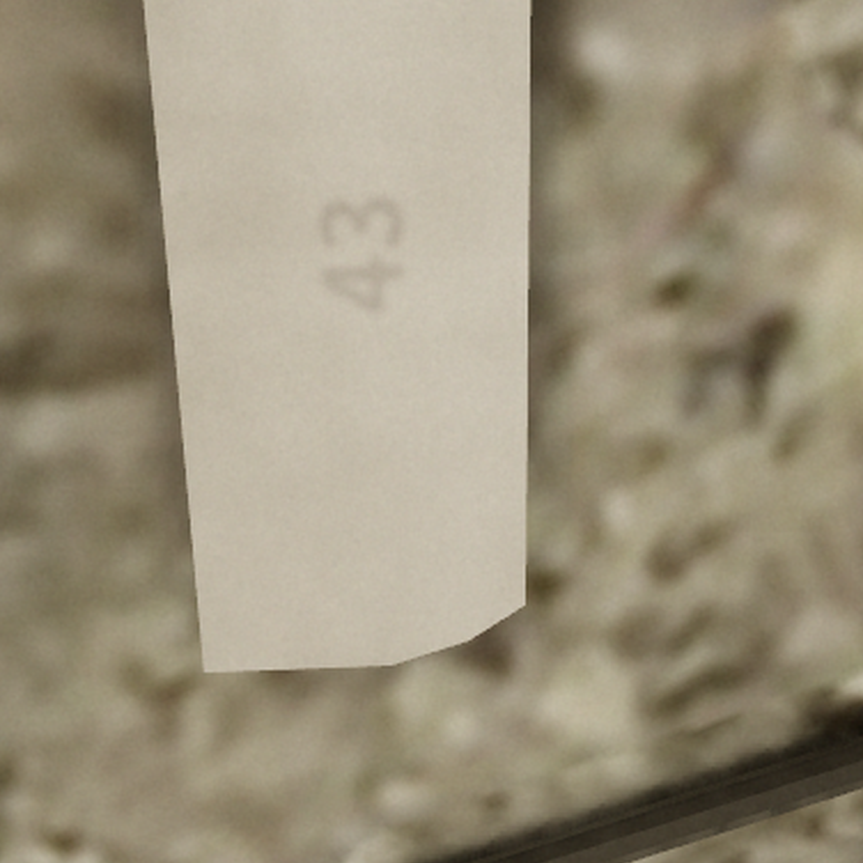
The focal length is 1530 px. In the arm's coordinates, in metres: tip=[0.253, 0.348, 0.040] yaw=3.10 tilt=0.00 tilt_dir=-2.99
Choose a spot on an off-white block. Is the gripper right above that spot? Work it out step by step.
Off-white block: at (359, 159)
Spot straight below the gripper: (379, 205)
Gap right in the picture: about -0.001 m
Gap up in the picture: about 0.004 m
Picture right, in the arm's axes = (cos(yaw), sin(yaw)) = (cos(3.10), sin(3.10)) = (-0.999, 0.042)
Picture up, in the arm's axes = (-sin(yaw), cos(yaw)) = (-0.042, -0.999)
Move = gap right * picture right + gap up * picture up = -0.001 * (-0.999, 0.042) + 0.004 * (-0.042, -0.999) = (0.001, -0.004) m
Target = tip + move = (0.253, 0.348) + (0.001, -0.004) = (0.254, 0.344) m
Distance to move = sqrt(0.001^2 + (-0.004)^2) = 0.004 m
Lined up (within 0.02 m)? 0.004 < 0.02, so yes
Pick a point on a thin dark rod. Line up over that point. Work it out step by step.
Thin dark rod: at (850, 756)
Spot straight below the gripper: (379, 205)
Gap right in the picture: about 0.041 m
Gap up in the picture: about -0.058 m
Picture right, in the arm's axes = (cos(yaw), sin(yaw)) = (cos(3.10), sin(3.10)) = (-0.999, 0.042)
Picture up, in the arm's axes = (-sin(yaw), cos(yaw)) = (-0.042, -0.999)
Move = gap right * picture right + gap up * picture up = 0.041 * (-0.999, 0.042) + (-0.058) * (-0.042, -0.999) = (-0.039, 0.060) m
Target = tip + move = (0.253, 0.348) + (-0.039, 0.060) = (0.214, 0.408) m
Distance to move = sqrt((-0.039)^2 + 0.060^2) = 0.072 m
Lined up to begin with (within 0.02 m)? 0.072 >= 0.02, so no
